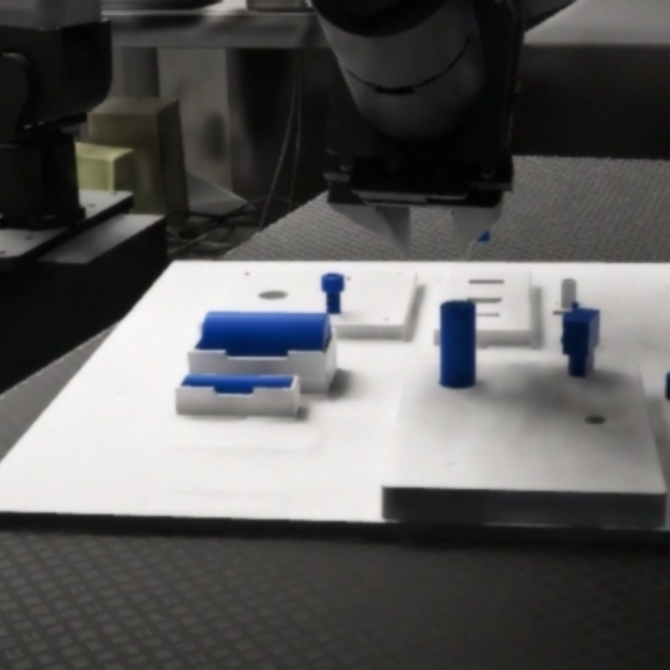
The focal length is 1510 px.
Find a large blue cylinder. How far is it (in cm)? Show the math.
Position in the image: (262, 339)
Edge pixels: (201, 334), (329, 334)
Size in pixels = 329 - 201 = 128 px
Actual size: about 6.1 cm
Distance from the camera = focal length * actual size / size in pixels = 1510 * 6.1 / 128 = 72.0 cm
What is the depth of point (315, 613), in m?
0.518
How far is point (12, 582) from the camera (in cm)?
54.9
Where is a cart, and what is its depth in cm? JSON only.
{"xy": [258, 34], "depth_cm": 200.7}
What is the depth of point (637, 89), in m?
2.089
